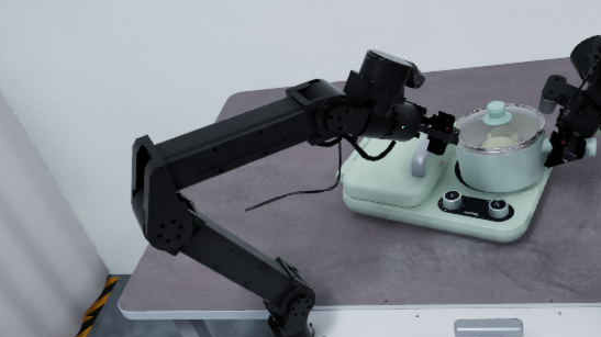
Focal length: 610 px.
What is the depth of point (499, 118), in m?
1.074
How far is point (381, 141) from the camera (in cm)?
125.0
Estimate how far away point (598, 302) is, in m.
0.953
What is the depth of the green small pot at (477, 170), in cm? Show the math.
True size ~ 14.9 cm
Edges: (460, 171), (545, 156)
Apparent size = sqrt((545 - 460)**2 + (171 - 156)**2) = 86 px
Distance from the camera = focal length * true size / apparent size = 610 * 14.9 / 86 = 105.7 cm
